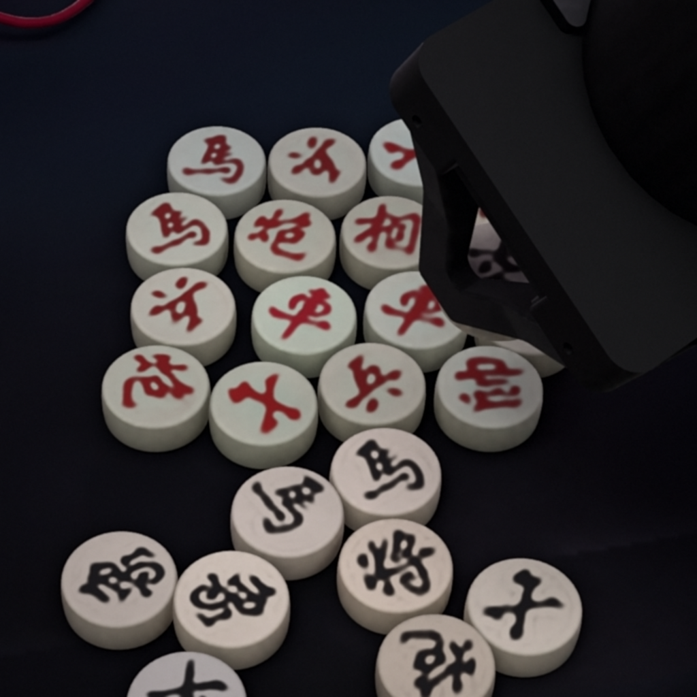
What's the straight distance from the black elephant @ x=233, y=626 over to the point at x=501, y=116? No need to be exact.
17 cm
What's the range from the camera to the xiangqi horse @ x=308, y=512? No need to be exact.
50 cm
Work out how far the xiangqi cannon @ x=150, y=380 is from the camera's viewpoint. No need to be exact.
52 cm
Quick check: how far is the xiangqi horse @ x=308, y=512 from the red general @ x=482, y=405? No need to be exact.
5 cm
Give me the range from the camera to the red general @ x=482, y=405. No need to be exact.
52 cm
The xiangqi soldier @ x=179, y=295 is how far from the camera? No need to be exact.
54 cm
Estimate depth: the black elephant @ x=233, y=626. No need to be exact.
48 cm
